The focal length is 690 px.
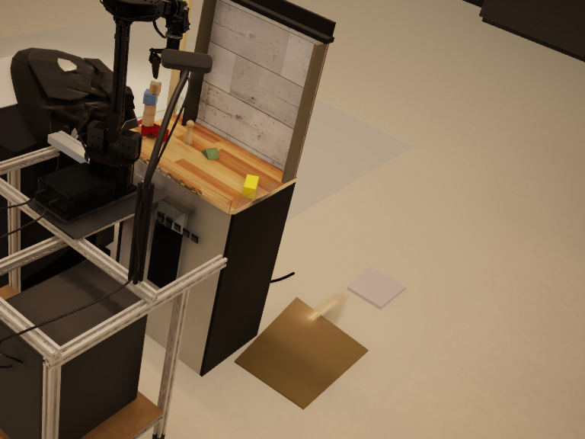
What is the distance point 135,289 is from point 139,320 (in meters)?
0.122

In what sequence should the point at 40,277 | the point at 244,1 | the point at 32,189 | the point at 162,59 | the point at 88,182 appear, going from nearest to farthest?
the point at 162,59, the point at 88,182, the point at 244,1, the point at 32,189, the point at 40,277

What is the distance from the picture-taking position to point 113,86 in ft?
4.370

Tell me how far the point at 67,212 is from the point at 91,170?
12.1 centimetres

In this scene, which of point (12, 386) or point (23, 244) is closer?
point (12, 386)

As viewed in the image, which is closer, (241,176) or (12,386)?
(12,386)

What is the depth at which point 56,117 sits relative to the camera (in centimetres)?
172.4

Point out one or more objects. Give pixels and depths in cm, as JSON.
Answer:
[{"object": "yellow rectangular block", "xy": [253, 184], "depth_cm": 158.4}]

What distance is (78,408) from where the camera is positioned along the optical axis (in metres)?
1.331

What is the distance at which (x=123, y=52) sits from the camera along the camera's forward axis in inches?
50.88

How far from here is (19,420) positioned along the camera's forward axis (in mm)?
1303

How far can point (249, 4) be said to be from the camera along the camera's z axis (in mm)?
1579

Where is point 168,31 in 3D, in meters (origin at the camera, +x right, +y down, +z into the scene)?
(-0.280, -0.424, 1.564)

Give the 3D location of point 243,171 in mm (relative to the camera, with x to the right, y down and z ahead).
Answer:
(-119, -118, 1682)

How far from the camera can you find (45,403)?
114.8 centimetres

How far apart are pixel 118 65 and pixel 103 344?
525 millimetres

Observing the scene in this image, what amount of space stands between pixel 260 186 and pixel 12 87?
0.780m

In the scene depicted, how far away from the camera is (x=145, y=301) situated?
4.092ft
